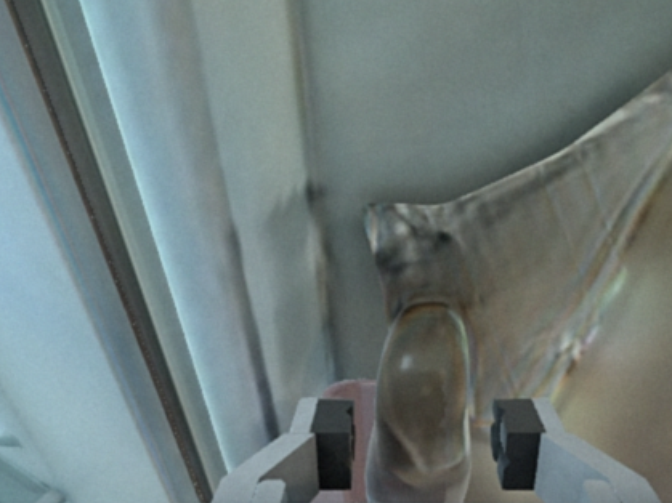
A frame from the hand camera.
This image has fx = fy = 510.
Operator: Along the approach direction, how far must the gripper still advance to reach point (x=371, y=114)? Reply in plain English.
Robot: The fingertips would draw even with point (x=371, y=114) after a forward move of 1.9 in.
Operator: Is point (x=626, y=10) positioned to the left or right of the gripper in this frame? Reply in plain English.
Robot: Point (x=626, y=10) is positioned to the gripper's right.
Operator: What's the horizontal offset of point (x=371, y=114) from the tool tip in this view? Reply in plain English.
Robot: The lateral shift required before the jaws line up with point (x=371, y=114) is 0.6 in to the left.
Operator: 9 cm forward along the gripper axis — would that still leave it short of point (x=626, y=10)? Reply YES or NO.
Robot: NO
